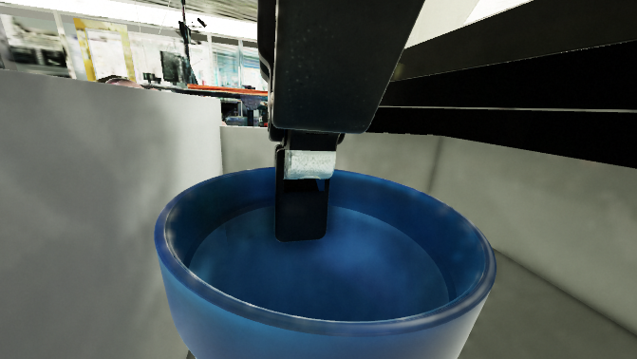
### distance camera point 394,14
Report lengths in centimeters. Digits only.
4.3

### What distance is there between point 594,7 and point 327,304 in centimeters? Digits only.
13.8

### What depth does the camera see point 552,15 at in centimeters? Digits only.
7.6

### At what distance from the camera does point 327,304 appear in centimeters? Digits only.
10.4

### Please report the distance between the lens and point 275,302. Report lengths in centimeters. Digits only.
10.0

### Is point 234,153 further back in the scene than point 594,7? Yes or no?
Yes

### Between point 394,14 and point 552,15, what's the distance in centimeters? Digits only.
7.5

